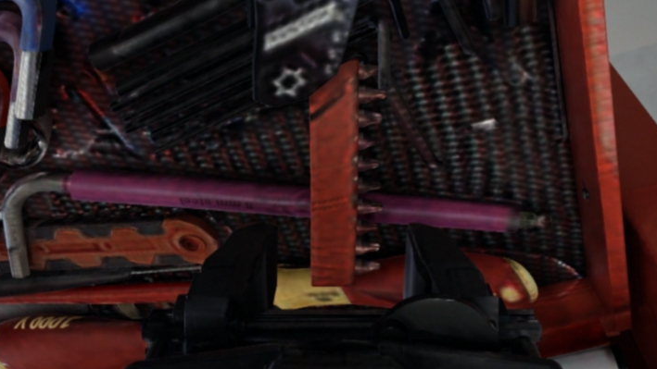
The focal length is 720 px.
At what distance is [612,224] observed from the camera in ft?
0.786

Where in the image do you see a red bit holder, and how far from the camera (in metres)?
(334, 174), 0.244 metres

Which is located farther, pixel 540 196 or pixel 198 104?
pixel 540 196

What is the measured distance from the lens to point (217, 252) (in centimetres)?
19.6

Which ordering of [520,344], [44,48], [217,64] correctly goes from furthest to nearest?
[217,64]
[44,48]
[520,344]

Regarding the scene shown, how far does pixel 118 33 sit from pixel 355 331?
0.121 m

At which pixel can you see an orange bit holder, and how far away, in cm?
[150,238], 27.2 cm

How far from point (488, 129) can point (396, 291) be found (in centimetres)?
7.2

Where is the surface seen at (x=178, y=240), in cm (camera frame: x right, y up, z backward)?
(-5.7, -2.1, -27.3)

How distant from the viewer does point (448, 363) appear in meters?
0.156

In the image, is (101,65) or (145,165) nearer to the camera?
(101,65)

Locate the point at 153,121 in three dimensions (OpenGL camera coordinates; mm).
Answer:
(-57, 20, -232)

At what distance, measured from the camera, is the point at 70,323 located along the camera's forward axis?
28.8cm

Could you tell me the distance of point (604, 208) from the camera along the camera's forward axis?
0.773 ft

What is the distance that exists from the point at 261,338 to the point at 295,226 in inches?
4.15

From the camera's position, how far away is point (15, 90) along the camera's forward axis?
22.5 centimetres

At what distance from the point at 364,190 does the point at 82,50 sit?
0.105m

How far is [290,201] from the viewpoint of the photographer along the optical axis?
0.848ft

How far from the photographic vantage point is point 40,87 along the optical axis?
219 millimetres
